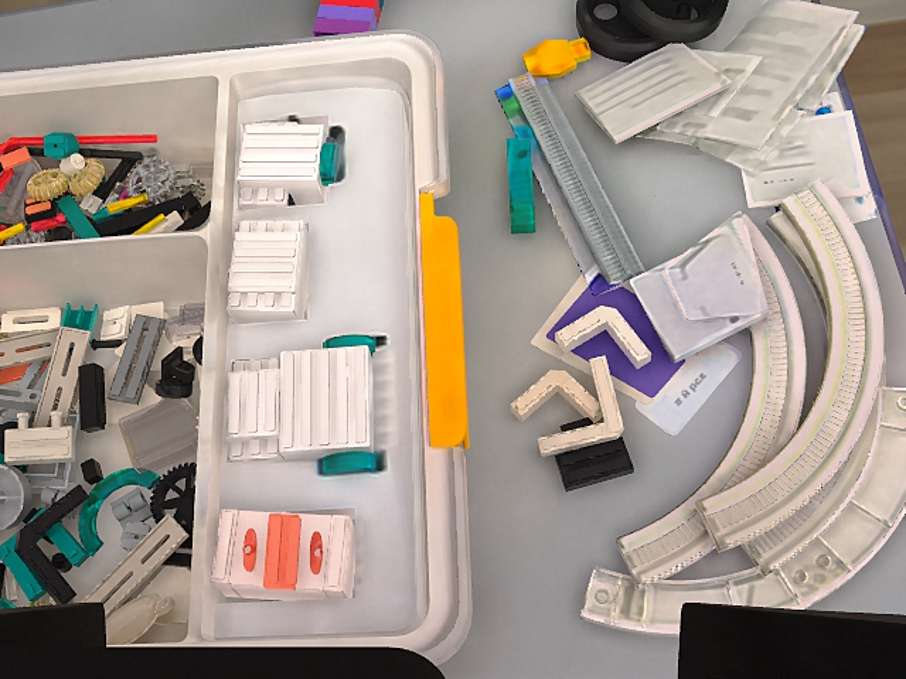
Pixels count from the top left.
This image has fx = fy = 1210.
Q: Estimate how far from the lens the grey slotted bar at [119, 395] is.
A: Its depth is about 0.602 metres.
Q: Distance of the white angle brick at [532, 398] from the lens?
A: That's 0.581 metres.
Q: gripper aperture needed for the grey straight rails at [535, 102]?
A: Something like 0.029 metres.
Q: closer one? the white ribbed block at [262, 427] / the grey straight rails at [535, 102]
A: The white ribbed block.
